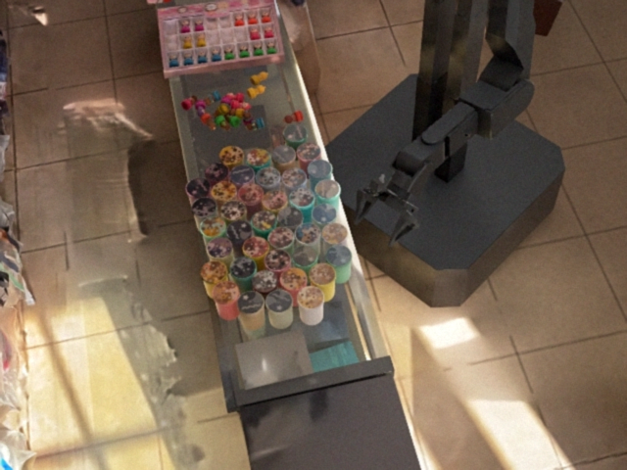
(1) How far is the pink grid tray located at (217, 12) from where the picture was taken? I need it in metres. Answer in JSON.
Solution: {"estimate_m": 2.15}
(2) How far is the white pot located at (312, 320) from where the picture was taken? I need it in metres. Answer in JSON.
Solution: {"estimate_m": 1.68}
(3) How far is the point at (483, 211) from me, looking through this camera? I need it in metres. Answer in JSON.
Solution: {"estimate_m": 2.68}
(4) How far away from the viewer does the point at (311, 218) sit? I need it in metres. Answer in JSON.
Solution: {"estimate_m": 1.81}
(5) Please report the distance between the lens and the point at (359, 131). I need it in metres. Answer in JSON.
Solution: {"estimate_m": 2.87}
(6) Need to know if the point at (225, 180) is further from the camera than the point at (381, 211). Answer in JSON.
Solution: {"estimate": false}
(7) Now find how far the point at (240, 225) is from the pink grid tray located at (217, 12). I need it in metres. Answer in JSON.
Solution: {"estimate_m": 0.66}
